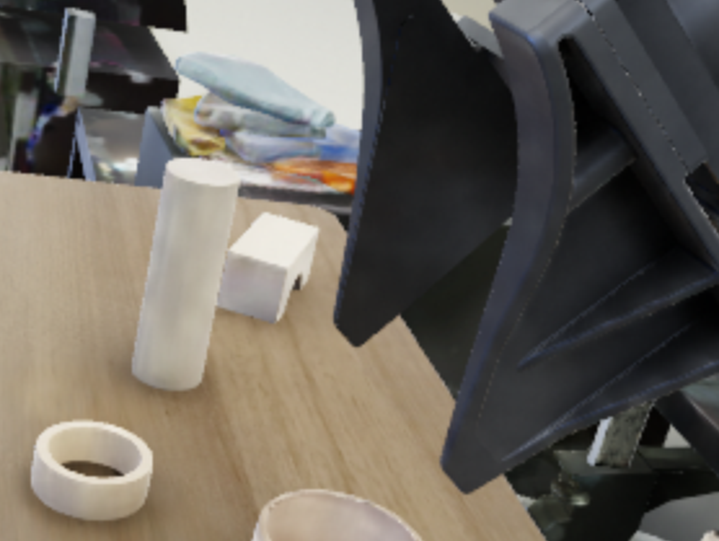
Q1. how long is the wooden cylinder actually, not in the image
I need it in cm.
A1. 9.4 centimetres

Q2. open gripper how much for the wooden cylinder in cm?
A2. 2.9 centimetres

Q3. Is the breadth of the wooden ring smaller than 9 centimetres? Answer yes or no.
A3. yes

